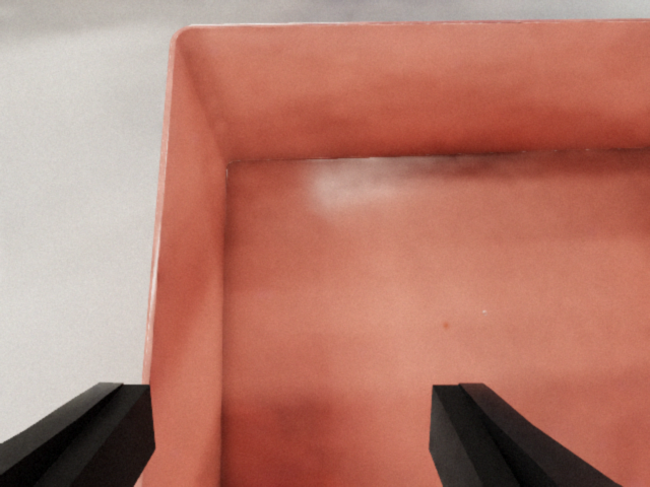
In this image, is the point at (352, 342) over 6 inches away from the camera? yes
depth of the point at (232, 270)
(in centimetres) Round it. That's 27 centimetres.
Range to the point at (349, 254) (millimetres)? 276 millimetres or so.
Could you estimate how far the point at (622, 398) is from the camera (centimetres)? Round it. The depth is 25 centimetres.
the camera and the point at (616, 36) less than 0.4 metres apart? yes
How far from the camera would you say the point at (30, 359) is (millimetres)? Its depth is about 247 millimetres.
